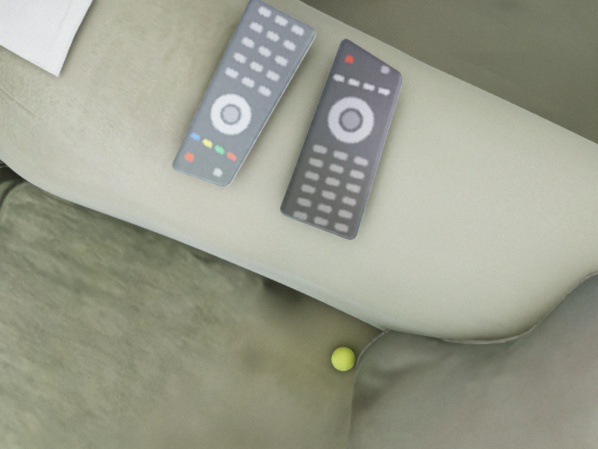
The surface at column 435, row 14 is less than 9 feet from camera, true? Write 1 for yes and 0 for no.

1

If I drew a straight line from the surface at column 29, row 445 to the yellow ball at column 341, row 362, how long would it be? In feet, please.

1.4

Quick check: how far is the surface at column 435, row 14 from the remote control at column 336, row 207? In feet, please.

2.8

Depth reading at the remote control at column 336, row 207? In feet, please.

3.3

